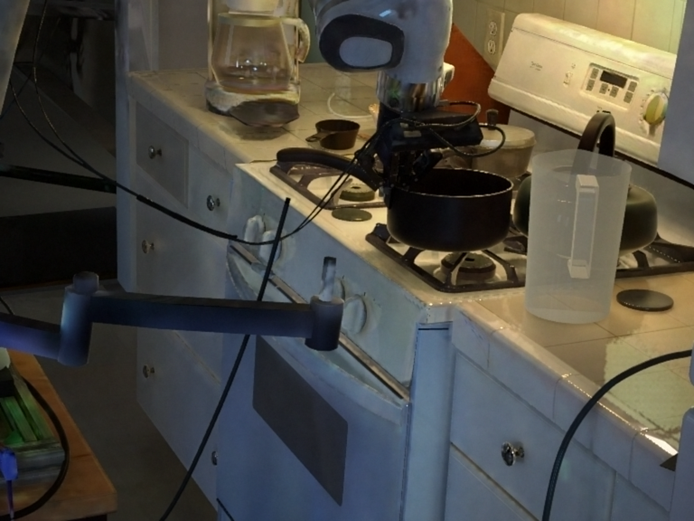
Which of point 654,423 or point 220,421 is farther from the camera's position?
point 220,421

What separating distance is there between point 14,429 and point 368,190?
34.89 inches

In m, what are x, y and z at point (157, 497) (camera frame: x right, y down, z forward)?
(-0.433, 0.540, 3.284)

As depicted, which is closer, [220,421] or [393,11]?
[393,11]

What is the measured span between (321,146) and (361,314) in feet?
2.32

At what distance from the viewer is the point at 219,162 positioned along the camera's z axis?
9.030 ft

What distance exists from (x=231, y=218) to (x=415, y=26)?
79.1 cm

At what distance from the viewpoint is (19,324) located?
45.98 inches

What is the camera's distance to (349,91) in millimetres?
3178

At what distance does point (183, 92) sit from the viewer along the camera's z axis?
309.8 centimetres

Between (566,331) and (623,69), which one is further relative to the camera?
(623,69)

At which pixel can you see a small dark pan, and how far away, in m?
(335, 139), 2.679 m

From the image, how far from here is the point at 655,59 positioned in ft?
7.71

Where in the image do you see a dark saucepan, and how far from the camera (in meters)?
[455, 197], 2.019 meters

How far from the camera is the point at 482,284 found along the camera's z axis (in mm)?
2021

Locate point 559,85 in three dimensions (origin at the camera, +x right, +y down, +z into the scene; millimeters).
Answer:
(379, -311, 2557)

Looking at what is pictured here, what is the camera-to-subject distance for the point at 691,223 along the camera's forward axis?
229.5 cm

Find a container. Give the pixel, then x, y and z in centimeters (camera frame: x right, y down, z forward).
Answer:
[258,58], at (-17.6, -40.4, 287.7)

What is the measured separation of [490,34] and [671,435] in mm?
1549

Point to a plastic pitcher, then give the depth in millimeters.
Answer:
(569,201), 1834 millimeters

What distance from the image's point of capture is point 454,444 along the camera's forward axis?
199.8cm
